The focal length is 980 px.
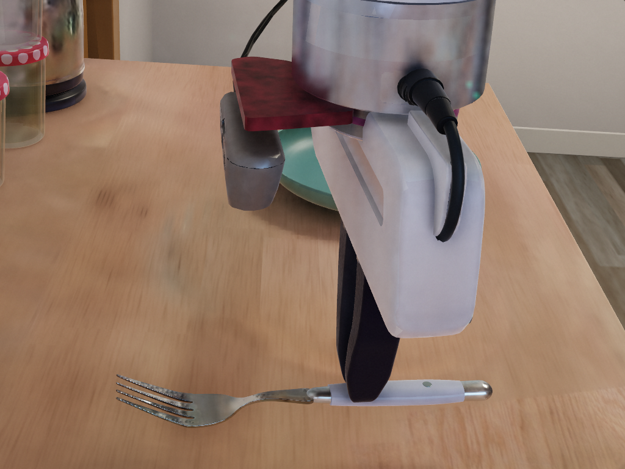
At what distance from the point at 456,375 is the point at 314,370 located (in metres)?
0.089

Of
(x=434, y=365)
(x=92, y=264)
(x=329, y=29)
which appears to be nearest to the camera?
(x=329, y=29)

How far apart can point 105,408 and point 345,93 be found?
0.256 meters

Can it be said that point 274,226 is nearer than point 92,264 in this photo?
No

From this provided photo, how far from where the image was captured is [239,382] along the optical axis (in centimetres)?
59.1

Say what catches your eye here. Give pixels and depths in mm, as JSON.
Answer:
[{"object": "fork", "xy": [217, 408], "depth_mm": 515}]

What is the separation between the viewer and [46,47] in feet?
2.828

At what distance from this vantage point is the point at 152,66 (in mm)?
1113

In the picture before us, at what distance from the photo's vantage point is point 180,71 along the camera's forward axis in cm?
110.2

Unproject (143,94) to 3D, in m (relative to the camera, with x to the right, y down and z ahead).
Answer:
(-0.177, -0.147, 1.028)

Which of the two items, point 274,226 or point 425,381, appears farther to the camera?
point 274,226

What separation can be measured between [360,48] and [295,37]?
0.040 m

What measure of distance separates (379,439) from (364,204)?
0.588 feet

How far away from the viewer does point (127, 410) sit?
1.839 feet

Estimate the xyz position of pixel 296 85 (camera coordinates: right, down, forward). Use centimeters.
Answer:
(-0.7, -6.8, 44.6)

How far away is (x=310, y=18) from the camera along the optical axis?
0.406 m

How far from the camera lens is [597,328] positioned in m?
0.675

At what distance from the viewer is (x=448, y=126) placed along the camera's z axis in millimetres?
360
